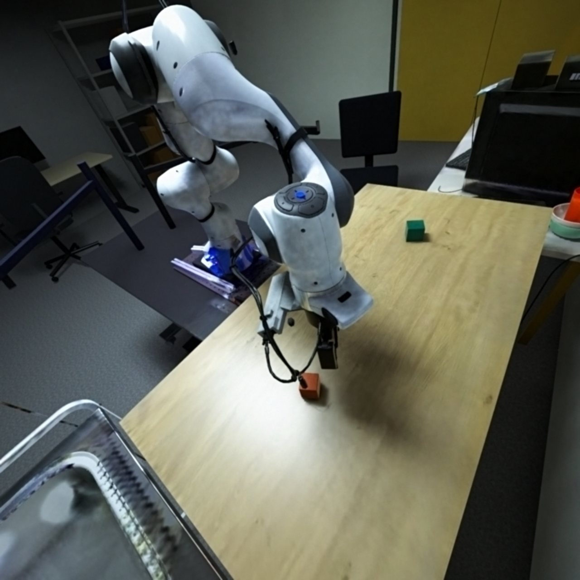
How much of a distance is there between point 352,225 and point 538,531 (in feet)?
4.287

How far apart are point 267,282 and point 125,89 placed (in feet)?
1.851

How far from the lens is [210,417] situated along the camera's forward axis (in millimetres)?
608

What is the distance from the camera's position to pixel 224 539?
0.456 meters

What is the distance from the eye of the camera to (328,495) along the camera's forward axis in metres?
0.471

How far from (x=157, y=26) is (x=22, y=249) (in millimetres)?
740

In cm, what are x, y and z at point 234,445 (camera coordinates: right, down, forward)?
(-11.2, 31.6, 55.7)

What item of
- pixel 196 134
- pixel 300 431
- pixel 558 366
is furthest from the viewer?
pixel 558 366

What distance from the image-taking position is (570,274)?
1136mm

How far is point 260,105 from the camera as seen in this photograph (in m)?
0.425

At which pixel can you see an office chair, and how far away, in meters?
(392,171), 2.134 meters

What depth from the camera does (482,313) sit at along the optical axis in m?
0.662

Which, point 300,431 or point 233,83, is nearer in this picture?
point 233,83

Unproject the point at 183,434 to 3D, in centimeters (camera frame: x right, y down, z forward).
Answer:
(-23.1, 31.3, 59.2)

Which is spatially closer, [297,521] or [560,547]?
[297,521]

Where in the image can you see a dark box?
[529, 69]

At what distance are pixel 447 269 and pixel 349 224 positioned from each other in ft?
1.260

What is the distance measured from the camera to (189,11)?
0.411 metres

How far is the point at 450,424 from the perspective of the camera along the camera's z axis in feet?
1.677
